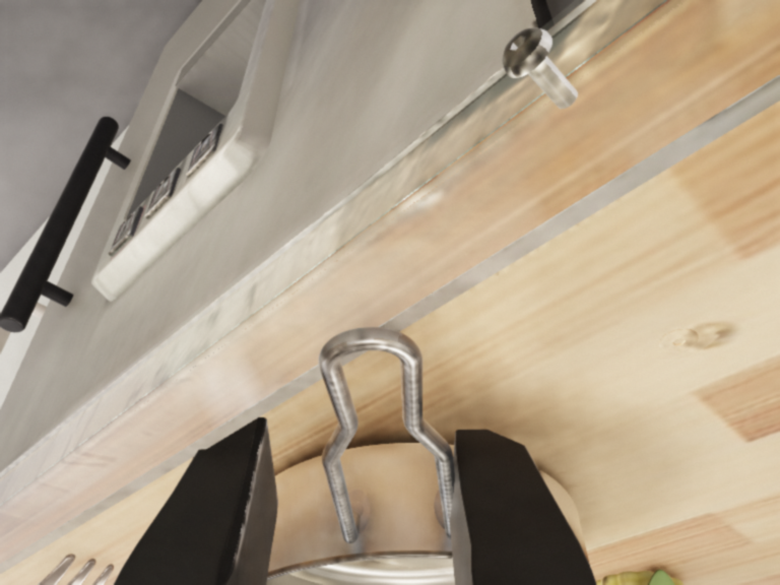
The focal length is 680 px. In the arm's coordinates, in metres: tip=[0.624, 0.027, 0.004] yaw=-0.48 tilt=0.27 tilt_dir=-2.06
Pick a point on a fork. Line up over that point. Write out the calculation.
Fork: at (65, 563)
Spot straight below the gripper: (369, 376)
Gap right in the picture ≈ -0.092 m
Gap up in the picture ≈ -0.090 m
Picture right, in the arm's axes = (cos(yaw), sin(yaw)) = (cos(-0.48), sin(-0.48)) = (0.887, -0.462)
Picture up, in the arm's axes = (-sin(yaw), cos(yaw)) = (0.462, 0.887)
Move = gap right * picture right + gap up * picture up = -0.092 * (0.887, -0.462) + (-0.090) * (0.462, 0.887) = (-0.123, -0.037) m
Target = tip + move = (0.624, 0.027) + (-0.123, -0.037) = (0.501, -0.010) m
Distance to move = sqrt((-0.123)^2 + (-0.037)^2) = 0.128 m
Lined up before moving (within 0.02 m)? 0.128 >= 0.02, so no
